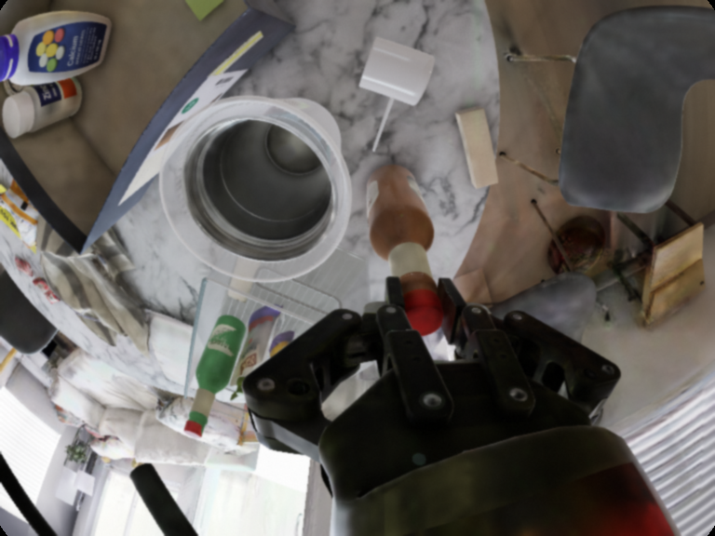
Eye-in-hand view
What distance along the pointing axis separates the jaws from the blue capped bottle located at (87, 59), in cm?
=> Approximately 6.9 centimeters.
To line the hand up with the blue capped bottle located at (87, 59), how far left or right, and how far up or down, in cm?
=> The offset is 30.5 centimeters to the left and 21.1 centimeters up.
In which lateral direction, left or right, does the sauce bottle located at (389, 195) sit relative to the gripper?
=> Left, I think.
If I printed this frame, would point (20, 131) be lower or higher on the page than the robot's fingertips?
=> In the frame, point (20, 131) appears higher than the robot's fingertips.
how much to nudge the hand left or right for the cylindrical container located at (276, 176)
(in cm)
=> About 11.1 centimeters to the left, I think.
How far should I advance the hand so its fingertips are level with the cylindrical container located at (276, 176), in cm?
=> I'd say 12.4 centimeters.
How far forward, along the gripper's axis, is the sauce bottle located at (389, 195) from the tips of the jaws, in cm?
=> The sauce bottle located at (389, 195) is 7.4 centimeters ahead.
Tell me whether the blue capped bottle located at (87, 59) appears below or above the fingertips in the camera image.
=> In the camera image, the blue capped bottle located at (87, 59) is above the fingertips.
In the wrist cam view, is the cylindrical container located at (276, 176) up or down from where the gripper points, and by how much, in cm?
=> Estimate: 5.8 centimeters up.
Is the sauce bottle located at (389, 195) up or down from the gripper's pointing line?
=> To aim directly at the sauce bottle located at (389, 195), the end effector must shift, in its own frame, up.
